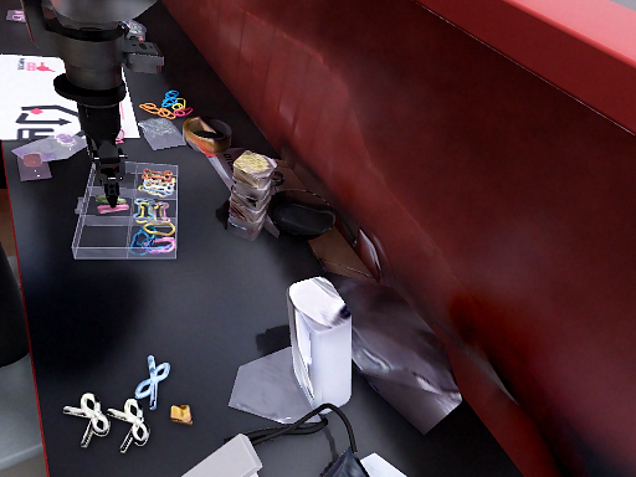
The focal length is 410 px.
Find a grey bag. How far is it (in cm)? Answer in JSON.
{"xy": [393, 364], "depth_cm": 50.4}
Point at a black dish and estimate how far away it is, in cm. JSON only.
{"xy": [292, 205], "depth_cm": 74.9}
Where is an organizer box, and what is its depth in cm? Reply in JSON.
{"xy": [116, 229], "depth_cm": 62.3}
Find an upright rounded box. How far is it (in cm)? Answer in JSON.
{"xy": [313, 359], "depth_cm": 43.9}
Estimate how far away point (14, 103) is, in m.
0.78
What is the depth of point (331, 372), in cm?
45.8
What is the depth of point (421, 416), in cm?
50.3
